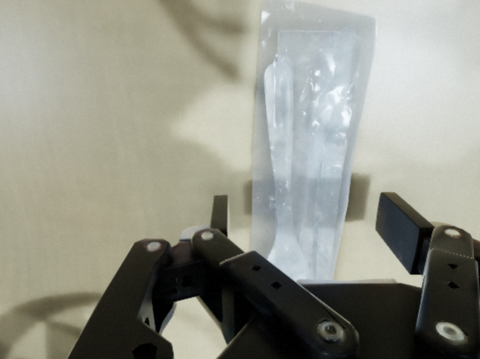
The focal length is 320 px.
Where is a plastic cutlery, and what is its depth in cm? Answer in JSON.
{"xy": [292, 163], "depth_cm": 16.2}
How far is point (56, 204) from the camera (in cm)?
18.3
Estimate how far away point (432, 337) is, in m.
0.068
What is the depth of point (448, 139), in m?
0.167
